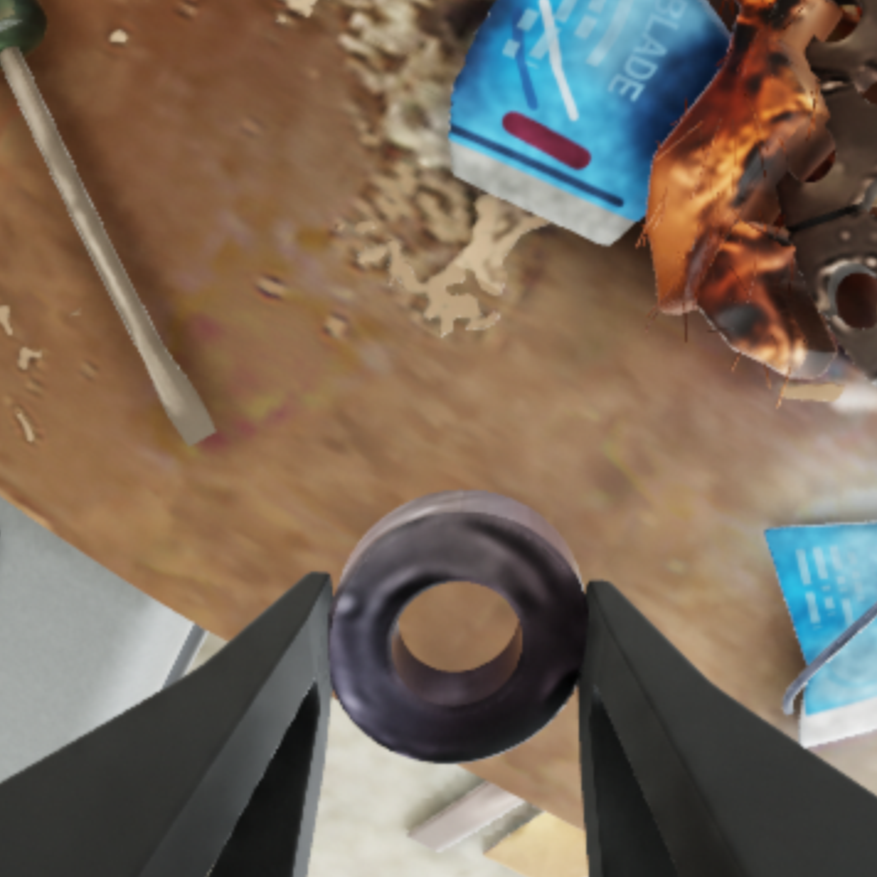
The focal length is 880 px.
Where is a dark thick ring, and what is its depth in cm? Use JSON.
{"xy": [360, 622], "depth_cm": 11.1}
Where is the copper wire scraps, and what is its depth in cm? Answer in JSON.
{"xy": [755, 124], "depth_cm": 15.4}
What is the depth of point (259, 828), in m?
0.094
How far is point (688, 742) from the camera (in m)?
0.068
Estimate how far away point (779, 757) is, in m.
0.064
